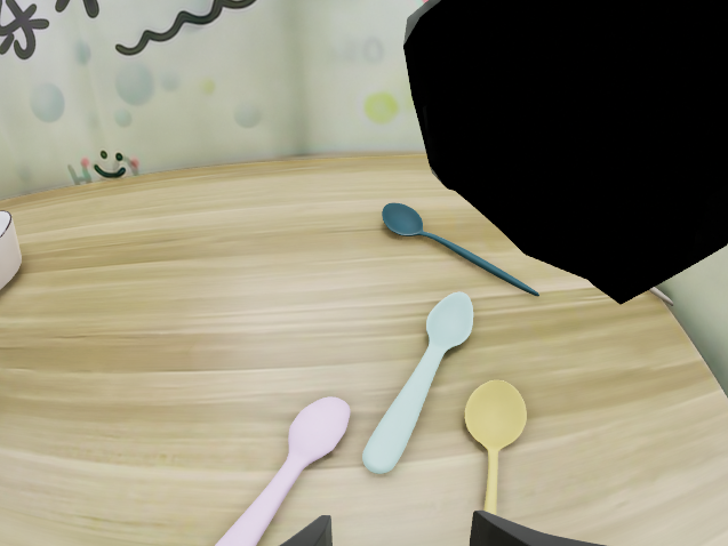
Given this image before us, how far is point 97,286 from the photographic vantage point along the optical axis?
1.168 ft

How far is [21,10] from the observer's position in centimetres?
33.8

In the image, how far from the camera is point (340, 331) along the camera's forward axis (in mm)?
317

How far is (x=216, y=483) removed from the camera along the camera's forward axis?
22.0cm

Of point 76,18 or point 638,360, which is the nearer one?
point 638,360

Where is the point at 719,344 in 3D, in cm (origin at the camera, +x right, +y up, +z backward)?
(30.8, -6.1, -26.7)

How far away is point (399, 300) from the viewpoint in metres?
0.34

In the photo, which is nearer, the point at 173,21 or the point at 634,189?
the point at 634,189

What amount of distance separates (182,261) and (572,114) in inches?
16.17

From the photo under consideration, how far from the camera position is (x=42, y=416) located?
0.792 feet

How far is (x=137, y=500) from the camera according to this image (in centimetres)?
20.5

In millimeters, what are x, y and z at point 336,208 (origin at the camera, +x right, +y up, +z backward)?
(-30, 71, -455)

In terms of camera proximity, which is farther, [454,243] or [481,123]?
[454,243]

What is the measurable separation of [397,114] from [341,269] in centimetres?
26.8

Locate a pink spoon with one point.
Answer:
[317, 420]

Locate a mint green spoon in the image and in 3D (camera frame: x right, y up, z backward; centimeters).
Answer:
(444,323), at (6.2, -3.9, -31.7)

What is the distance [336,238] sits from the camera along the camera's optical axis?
41.2 centimetres

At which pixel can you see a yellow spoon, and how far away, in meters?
[503,411], 0.252 meters

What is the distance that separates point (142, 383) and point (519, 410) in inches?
10.48

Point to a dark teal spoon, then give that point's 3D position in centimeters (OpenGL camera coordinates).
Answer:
(396, 216), at (3.3, 5.8, -42.4)

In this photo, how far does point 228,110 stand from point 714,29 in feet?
1.83
